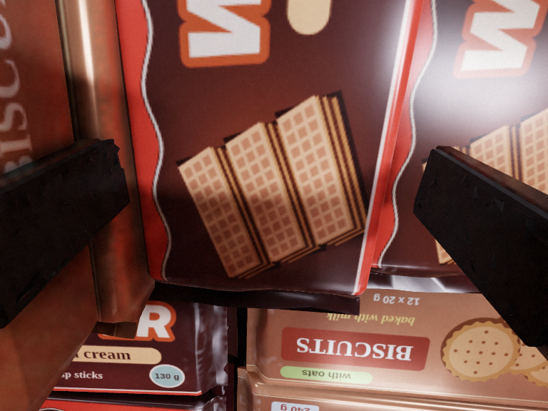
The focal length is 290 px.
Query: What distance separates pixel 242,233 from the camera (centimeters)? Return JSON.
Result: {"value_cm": 10.1}
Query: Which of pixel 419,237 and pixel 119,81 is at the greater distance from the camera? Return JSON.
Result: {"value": "pixel 419,237"}
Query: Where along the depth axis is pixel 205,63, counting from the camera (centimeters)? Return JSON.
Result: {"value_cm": 8.2}
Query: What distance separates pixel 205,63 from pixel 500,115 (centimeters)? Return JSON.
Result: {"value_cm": 10.2}
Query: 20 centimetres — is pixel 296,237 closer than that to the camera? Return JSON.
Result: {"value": true}
